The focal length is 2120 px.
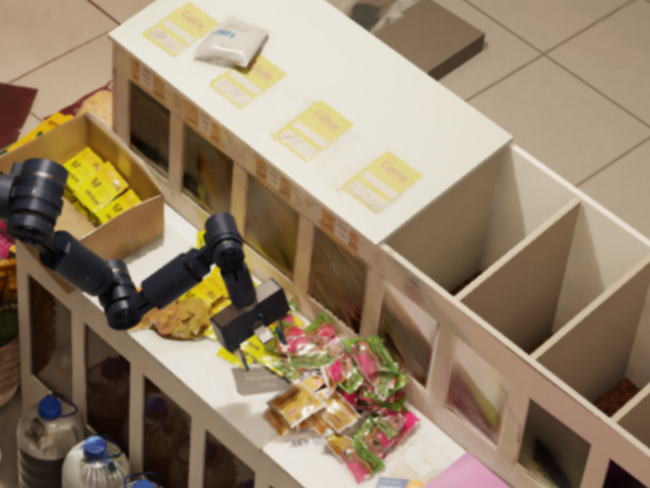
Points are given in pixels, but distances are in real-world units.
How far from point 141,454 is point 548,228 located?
119.3cm

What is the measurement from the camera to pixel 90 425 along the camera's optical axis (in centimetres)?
511.9

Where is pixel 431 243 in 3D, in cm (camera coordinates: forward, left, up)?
(455.3, -22.9, 0.1)

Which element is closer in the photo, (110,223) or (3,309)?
(110,223)

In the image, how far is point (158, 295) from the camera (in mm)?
4312

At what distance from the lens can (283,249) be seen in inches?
183.45

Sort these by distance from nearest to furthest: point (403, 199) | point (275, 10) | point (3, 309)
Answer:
point (403, 199) < point (275, 10) < point (3, 309)

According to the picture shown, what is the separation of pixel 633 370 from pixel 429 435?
1.538 feet

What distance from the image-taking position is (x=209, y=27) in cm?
475.0

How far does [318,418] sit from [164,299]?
1.455ft

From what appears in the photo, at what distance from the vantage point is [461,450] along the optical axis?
4481mm

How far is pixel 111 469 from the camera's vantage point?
493.1 centimetres

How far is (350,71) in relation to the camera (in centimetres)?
464.9

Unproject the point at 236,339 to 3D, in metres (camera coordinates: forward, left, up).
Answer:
(4.381, 0.183, -0.197)

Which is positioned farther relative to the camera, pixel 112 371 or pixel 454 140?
pixel 112 371

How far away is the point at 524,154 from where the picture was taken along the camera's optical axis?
177.42 inches

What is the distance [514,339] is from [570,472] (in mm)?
428
